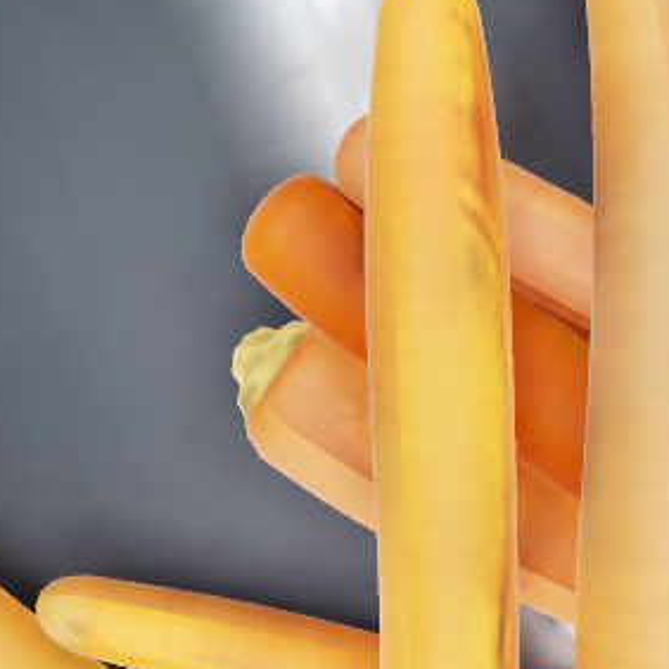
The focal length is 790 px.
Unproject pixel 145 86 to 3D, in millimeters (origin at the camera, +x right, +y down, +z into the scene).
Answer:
(-49, -62, 191)

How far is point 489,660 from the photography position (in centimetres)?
14.9

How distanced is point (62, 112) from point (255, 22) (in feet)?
0.180

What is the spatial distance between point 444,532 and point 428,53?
8.7cm

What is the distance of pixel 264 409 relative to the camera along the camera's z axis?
6.80 inches

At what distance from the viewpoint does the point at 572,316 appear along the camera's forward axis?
0.564 feet

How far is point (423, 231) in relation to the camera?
133 mm

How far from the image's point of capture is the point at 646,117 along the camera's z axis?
0.139 meters

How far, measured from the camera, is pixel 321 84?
189 millimetres

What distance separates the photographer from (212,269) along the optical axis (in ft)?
0.654

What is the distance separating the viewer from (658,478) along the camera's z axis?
5.12 inches

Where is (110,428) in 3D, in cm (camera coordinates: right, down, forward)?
(-6.1, 2.5, 20.9)

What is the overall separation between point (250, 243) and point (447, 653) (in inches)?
3.70

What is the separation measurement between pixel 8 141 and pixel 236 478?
0.109 m

